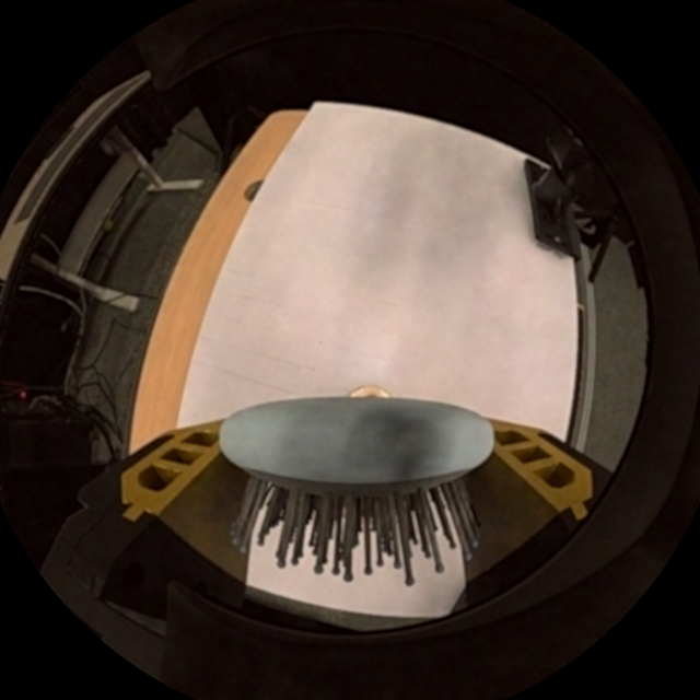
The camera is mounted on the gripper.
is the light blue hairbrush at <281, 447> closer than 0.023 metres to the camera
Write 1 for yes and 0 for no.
0
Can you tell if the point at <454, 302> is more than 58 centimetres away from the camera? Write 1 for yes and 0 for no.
0
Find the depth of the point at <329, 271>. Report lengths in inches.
~12 inches.
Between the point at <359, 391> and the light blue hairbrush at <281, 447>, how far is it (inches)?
~5 inches.
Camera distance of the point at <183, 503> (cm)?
~4 centimetres.
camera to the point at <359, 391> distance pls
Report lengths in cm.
~17 centimetres.
